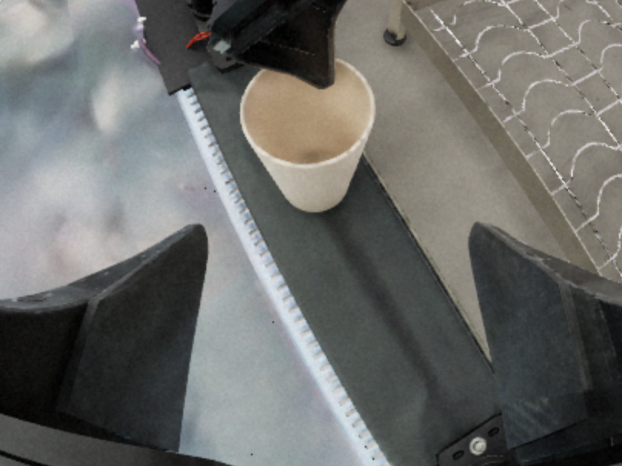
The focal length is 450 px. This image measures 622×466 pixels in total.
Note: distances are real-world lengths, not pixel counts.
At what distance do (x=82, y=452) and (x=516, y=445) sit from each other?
11.5 centimetres

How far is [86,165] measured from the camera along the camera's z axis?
0.424 meters

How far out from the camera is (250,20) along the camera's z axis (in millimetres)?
217

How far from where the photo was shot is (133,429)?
9.1 cm

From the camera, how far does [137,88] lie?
445 millimetres

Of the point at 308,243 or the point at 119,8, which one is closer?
the point at 308,243

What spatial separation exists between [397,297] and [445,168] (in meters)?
0.129

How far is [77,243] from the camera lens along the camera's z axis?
0.402 m

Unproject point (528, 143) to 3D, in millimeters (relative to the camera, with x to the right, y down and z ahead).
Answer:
(216, -86, 398)

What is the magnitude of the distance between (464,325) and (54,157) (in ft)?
1.463

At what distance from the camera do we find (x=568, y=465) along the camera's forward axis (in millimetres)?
65

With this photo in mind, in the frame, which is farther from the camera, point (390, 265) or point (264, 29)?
point (390, 265)

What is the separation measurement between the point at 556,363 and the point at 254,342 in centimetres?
30.7

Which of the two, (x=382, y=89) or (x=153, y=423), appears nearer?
(x=153, y=423)

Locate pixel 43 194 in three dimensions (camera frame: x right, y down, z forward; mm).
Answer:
(-287, -34, 419)

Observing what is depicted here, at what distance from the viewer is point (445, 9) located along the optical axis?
0.448 m

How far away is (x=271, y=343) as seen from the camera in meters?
0.368

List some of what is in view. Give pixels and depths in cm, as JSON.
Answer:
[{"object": "beige cup", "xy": [321, 140], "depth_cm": 38.5}]
